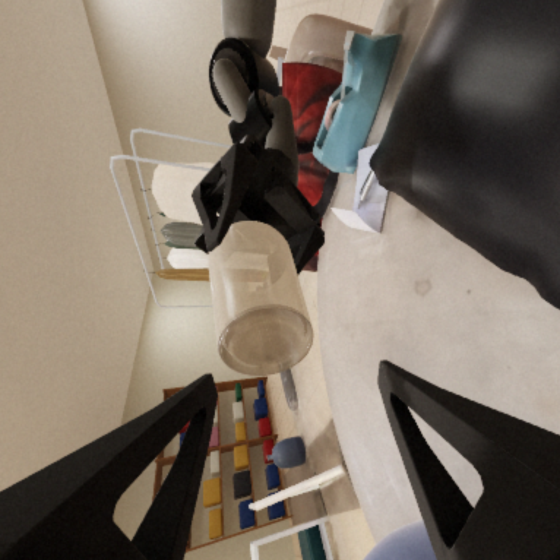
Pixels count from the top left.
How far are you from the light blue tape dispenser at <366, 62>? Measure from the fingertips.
41.5 cm in a straight line.
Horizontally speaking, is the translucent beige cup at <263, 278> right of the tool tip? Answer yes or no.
No.
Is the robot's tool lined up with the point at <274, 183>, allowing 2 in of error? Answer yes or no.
No.
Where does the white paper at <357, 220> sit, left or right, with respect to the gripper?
Right!
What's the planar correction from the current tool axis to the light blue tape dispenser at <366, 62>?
To line the gripper up with the light blue tape dispenser at <366, 62> in its own frame, it should move 10.1 cm right and 22.5 cm up.
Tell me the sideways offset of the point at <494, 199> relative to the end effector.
13.5 cm right, roughly.
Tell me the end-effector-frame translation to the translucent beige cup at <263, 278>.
Move the gripper 1.7 cm left, 3.5 cm up and 4.1 cm forward.
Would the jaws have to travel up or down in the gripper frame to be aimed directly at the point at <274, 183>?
In the end effector's frame, pointing straight at the point at <274, 183> requires the gripper to move up.
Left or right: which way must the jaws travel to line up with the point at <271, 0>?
Left, no doubt.
